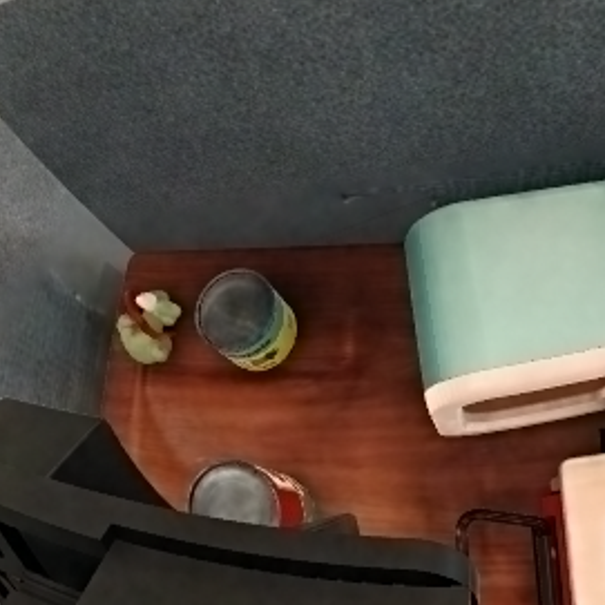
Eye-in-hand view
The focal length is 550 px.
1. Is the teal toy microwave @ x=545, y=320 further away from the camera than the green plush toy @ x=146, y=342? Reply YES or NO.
NO
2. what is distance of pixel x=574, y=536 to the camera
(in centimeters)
about 24.5 cm
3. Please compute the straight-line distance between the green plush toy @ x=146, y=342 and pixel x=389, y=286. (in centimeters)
about 20.7 cm
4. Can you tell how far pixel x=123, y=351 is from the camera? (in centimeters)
about 48.7 cm
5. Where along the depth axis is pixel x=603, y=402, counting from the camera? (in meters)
about 0.329 m
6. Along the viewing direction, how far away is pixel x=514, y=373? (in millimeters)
about 238 mm
